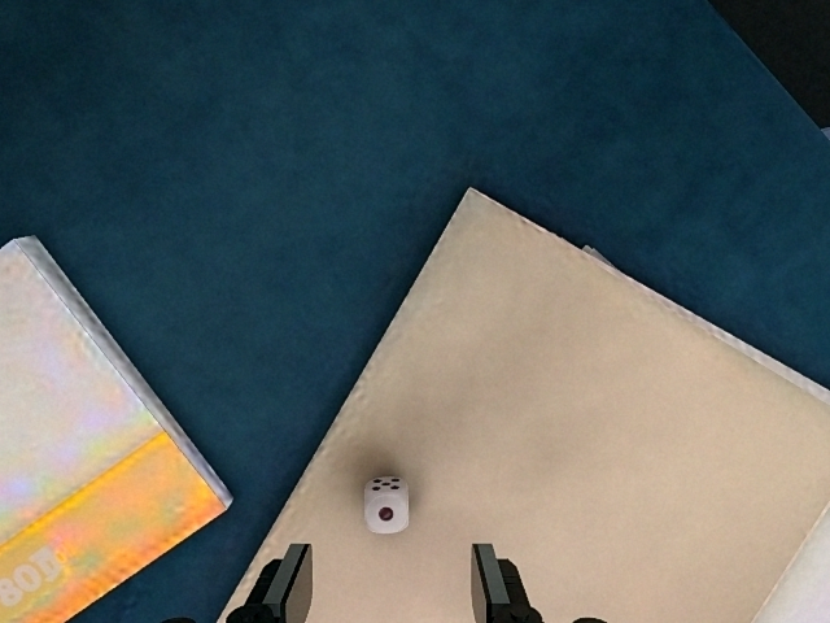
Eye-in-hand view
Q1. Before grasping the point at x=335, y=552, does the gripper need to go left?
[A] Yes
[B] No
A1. A

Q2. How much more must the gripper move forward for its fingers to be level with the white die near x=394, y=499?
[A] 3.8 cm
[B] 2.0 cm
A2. A

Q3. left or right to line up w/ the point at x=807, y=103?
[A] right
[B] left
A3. A

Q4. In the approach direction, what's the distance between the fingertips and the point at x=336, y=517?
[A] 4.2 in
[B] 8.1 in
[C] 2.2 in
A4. C

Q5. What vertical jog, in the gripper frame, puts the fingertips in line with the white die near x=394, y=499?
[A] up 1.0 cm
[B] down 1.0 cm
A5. A

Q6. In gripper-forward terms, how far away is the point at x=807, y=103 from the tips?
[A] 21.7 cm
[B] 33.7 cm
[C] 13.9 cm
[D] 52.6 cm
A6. C

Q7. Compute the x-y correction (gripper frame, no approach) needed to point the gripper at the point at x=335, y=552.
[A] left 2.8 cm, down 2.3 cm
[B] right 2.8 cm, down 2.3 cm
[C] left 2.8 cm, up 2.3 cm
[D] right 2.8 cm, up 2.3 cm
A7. A

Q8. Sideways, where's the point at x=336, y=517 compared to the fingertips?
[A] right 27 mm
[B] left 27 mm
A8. B

